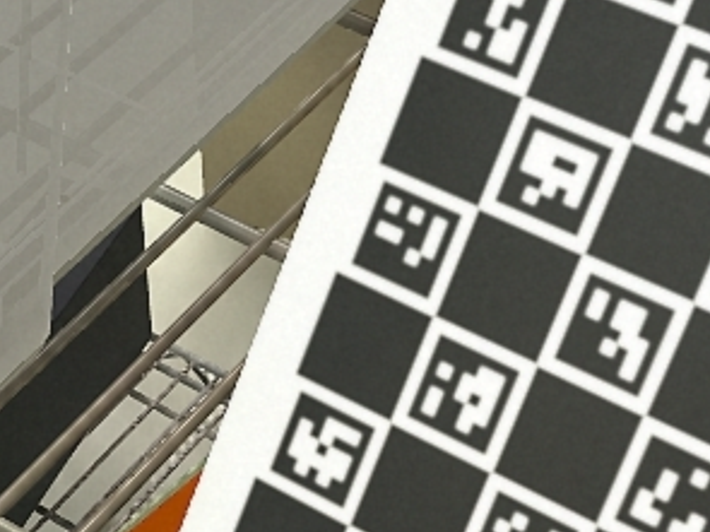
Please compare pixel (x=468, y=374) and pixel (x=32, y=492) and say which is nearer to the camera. pixel (x=468, y=374)
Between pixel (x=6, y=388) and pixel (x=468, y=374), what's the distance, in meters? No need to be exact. roughly 0.14 metres
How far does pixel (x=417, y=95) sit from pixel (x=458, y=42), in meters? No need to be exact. roughly 0.01 metres
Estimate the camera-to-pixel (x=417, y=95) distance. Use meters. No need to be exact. roughly 0.33 metres
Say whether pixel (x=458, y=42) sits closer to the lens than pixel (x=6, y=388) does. yes
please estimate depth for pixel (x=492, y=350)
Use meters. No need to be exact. roughly 0.32 metres
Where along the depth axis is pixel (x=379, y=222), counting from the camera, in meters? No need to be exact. roughly 0.33 metres
